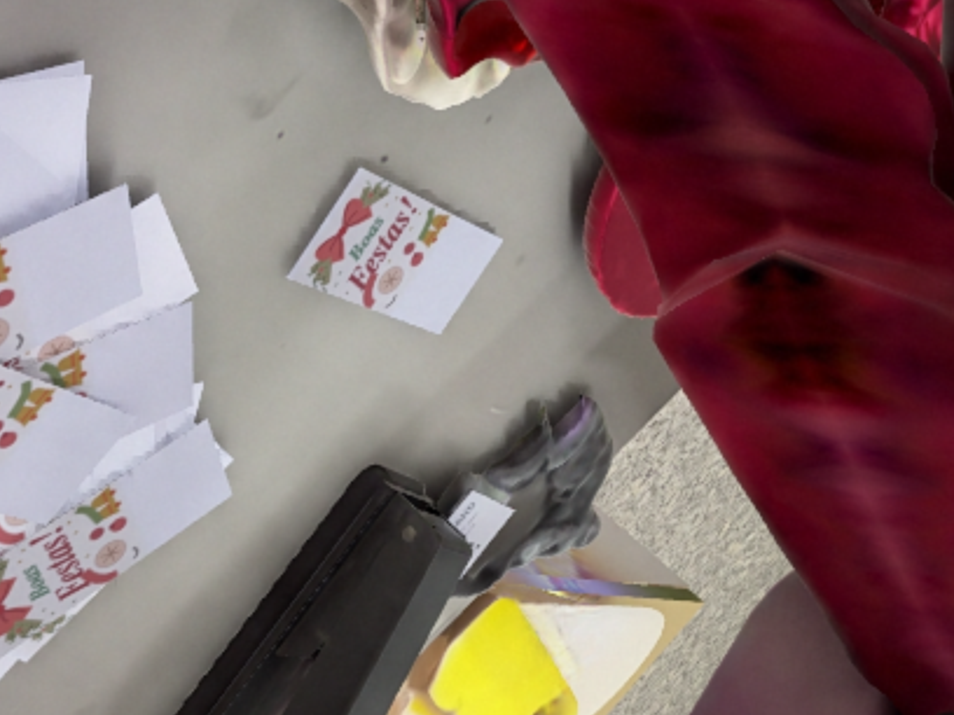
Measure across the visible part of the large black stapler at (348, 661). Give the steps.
Actual size ~ 5.2 cm
Edge pixels: (264, 598), (395, 697)
Size in the image = sqrt((395 - 264)**2 + (697 - 598)**2) = 164 px
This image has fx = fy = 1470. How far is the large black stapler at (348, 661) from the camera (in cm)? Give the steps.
Distance = focal length * actual size / size in the image = 1470 * 5.2 / 164 = 46.6 cm
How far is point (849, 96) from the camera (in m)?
0.094
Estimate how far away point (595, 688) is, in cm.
75.9
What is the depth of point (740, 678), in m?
0.085
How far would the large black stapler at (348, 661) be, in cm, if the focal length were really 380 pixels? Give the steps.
Distance = focal length * actual size / size in the image = 380 * 5.2 / 164 = 12.0 cm
